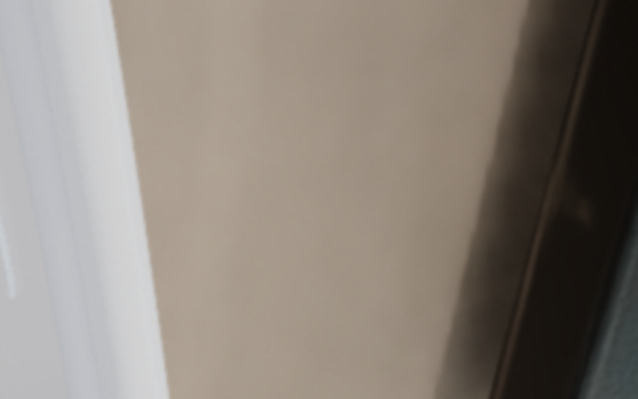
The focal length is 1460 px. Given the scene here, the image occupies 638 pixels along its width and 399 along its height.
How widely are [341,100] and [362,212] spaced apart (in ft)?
0.100

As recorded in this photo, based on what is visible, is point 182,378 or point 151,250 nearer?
point 151,250

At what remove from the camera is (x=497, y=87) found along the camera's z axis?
31.7 centimetres

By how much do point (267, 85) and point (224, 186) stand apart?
2.4cm

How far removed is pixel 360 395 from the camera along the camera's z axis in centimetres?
35.4

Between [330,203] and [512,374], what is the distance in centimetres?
5.6

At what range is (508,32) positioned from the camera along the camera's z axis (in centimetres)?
30.9

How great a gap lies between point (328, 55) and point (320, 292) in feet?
0.200

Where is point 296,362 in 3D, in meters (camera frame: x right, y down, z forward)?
(-0.005, 0.038, 0.340)

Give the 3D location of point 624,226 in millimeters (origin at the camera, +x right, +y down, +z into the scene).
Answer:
(58, 5, 281)

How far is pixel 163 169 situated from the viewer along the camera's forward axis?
0.296m

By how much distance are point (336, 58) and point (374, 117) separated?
1.8 cm

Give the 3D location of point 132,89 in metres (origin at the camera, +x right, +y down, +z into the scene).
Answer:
(-0.036, -0.021, 0.282)

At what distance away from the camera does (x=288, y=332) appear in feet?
1.095

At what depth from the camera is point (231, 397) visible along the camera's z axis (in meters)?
0.338

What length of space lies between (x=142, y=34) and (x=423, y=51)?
0.202 ft

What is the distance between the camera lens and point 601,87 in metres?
0.284

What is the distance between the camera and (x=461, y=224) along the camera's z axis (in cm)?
33.5

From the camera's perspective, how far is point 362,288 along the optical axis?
33.5 cm
